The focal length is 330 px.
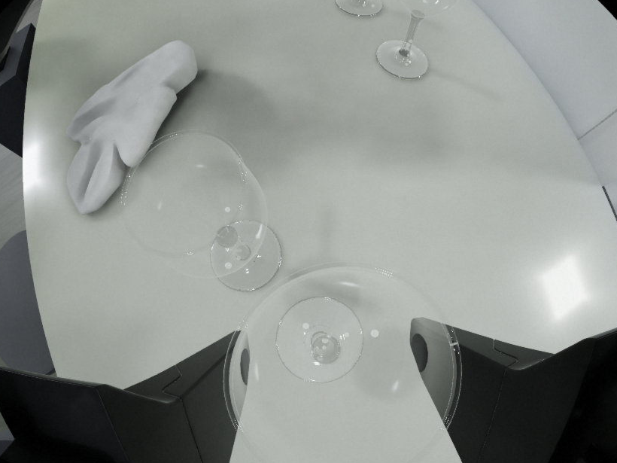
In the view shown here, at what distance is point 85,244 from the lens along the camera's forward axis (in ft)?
0.821

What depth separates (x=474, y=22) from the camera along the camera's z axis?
321mm

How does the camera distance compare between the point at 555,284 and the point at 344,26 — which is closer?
the point at 555,284

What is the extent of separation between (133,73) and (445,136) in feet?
0.968

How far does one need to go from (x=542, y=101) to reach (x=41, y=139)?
567mm

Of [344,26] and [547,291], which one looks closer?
[547,291]

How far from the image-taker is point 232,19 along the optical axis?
313 millimetres

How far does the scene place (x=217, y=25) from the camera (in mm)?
311

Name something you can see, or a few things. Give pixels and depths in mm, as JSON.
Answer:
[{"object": "white cloth", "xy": [110, 131], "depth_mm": 252}, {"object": "clear wine glass", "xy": [361, 412], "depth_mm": 109}]

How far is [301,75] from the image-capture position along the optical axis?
0.954 ft

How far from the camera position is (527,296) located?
241 millimetres

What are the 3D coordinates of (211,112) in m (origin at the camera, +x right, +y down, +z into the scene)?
(-0.088, -0.109, 0.281)

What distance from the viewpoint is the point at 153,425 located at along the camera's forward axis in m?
0.044

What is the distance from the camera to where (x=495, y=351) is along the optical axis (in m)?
0.065

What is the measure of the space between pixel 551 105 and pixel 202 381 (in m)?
0.420

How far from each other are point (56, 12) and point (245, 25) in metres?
0.361

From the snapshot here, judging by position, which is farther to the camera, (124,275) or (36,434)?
(124,275)

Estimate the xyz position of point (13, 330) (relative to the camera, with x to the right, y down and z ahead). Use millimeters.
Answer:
(-618, 200, 478)
